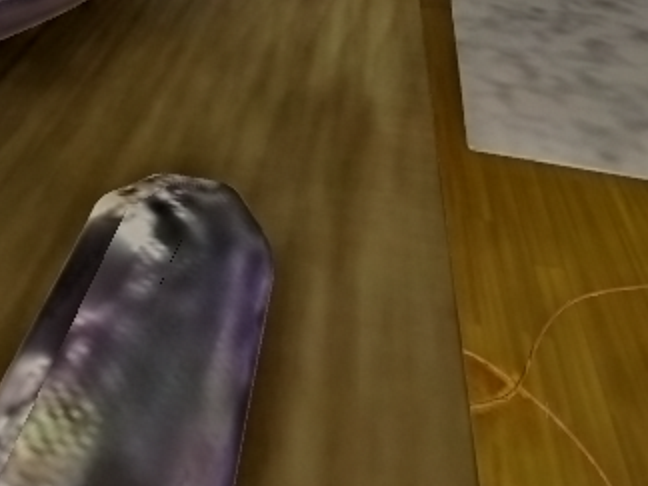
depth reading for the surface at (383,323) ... 0.104 m.
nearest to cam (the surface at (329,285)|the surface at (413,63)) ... The surface at (329,285).
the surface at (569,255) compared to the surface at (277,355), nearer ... The surface at (277,355).
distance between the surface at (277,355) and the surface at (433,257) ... 0.039 m.
